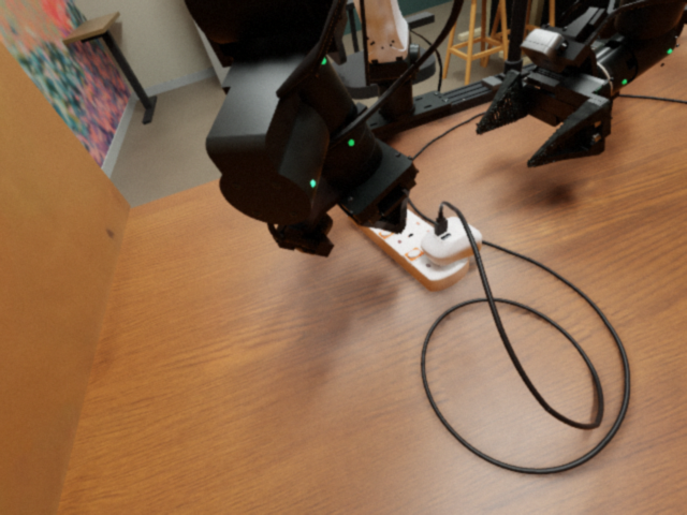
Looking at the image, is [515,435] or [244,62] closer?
[244,62]

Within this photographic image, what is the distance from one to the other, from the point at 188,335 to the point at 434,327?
303 mm

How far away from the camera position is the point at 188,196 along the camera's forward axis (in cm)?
69.0

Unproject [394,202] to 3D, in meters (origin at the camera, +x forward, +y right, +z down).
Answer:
(0.305, 0.043, -0.047)

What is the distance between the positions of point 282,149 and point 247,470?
0.29 m

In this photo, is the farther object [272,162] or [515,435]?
[515,435]

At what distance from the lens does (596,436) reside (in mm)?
296

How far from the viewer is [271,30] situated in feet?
0.67

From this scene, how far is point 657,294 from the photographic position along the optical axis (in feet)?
1.21

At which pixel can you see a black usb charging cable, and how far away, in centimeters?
(601, 447), 28.2 centimeters

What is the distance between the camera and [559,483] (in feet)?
0.92

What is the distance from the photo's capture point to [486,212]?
49.9cm

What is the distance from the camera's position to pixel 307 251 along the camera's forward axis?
1.094ft

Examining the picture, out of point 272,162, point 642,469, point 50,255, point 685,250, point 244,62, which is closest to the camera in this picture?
point 272,162

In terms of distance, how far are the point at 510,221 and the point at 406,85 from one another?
1.048ft

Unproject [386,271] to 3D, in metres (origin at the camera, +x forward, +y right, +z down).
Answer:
(0.462, 0.056, 0.019)

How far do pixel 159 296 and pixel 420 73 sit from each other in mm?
1506

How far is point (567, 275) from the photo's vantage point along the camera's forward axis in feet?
1.33
